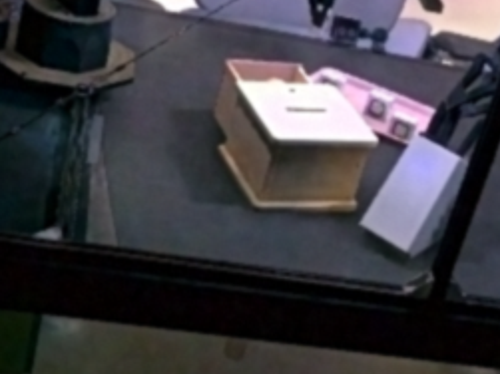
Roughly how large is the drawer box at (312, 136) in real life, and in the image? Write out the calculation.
Physical size: about 20.5 cm
Opposite edges: (227, 136), (375, 136)
Size in the image = 375 - 227 = 148 px
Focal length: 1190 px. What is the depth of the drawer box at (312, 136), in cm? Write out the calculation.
Distance from the camera = focal length * physical size / size in the image = 1190 * 20.5 / 148 = 164.8 cm
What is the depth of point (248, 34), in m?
1.998
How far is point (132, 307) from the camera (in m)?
1.383
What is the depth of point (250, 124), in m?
1.541
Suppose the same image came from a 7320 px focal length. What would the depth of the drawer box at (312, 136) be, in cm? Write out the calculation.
Distance from the camera = focal length * physical size / size in the image = 7320 * 20.5 / 148 = 1013.9 cm
